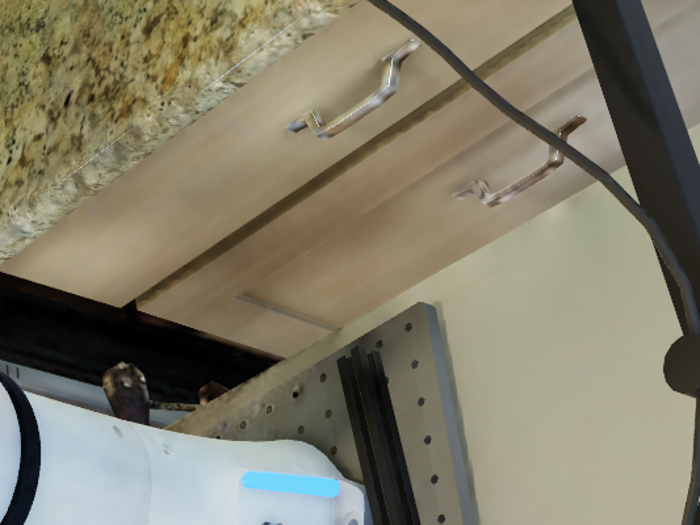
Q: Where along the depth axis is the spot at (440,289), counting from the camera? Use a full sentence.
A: The distance between the lens and the spot at (440,289) is 126cm.
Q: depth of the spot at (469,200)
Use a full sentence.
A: Measured from the camera, the spot at (469,200) is 162cm away.
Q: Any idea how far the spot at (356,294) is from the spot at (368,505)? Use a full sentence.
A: A string stretched from the spot at (356,294) to the spot at (368,505) would measure 53cm.
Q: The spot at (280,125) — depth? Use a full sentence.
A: From the lens, the spot at (280,125) is about 148cm away.
